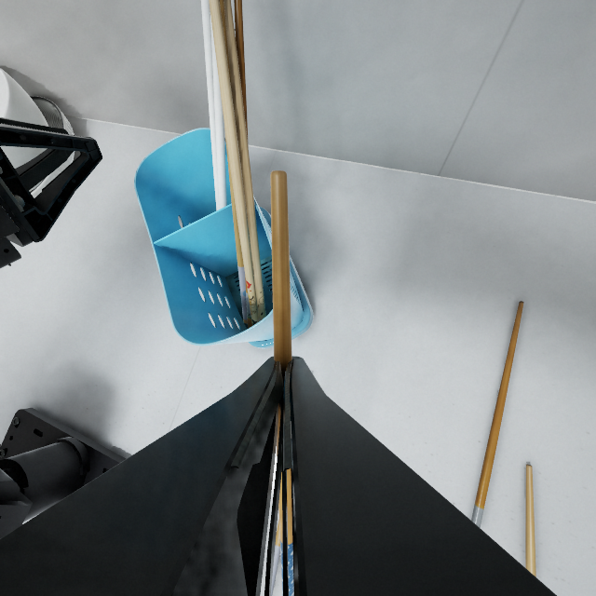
Q1. how far is the brown chopstick at column 239, row 31 away from the gripper tips
A1. That's about 16.8 cm.

Q2. How far must the arm move sideways so the gripper is aligned with the pale chopstick at column 250, row 215?
A2. Maybe 2.9 cm left.

Q3. how far forward along the approach axis is the pale chopstick at column 250, row 215 relative to the finger tips
A3. 12.5 cm more.

Q4. the move, not forward, that aims the claw at the white chopstick at column 205, row 5?
A4. Shift 4.6 cm left and 15.1 cm up.

Q5. What's the image-vertical offset of the pale chopstick at column 250, row 215 from the gripper's line in the wrist camera?
A5. Offset is 3.9 cm up.

Q6. In the approach direction, what's the distance between the fingertips and the white chopstick at column 205, row 5?
A6. 12.2 cm from the fingertips.

